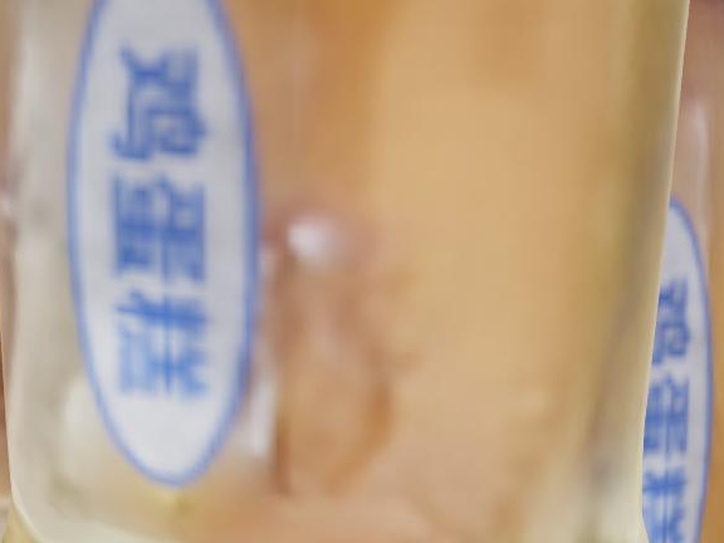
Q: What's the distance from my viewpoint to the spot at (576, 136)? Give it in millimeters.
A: Approximately 107 mm
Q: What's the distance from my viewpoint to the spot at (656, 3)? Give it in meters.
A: Approximately 0.11 m
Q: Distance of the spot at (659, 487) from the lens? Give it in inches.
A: Approximately 6 in
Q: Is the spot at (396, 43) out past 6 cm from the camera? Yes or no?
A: Yes
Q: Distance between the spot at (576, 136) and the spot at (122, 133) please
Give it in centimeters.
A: Approximately 5 cm
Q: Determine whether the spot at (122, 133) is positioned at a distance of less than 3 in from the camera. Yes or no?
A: No
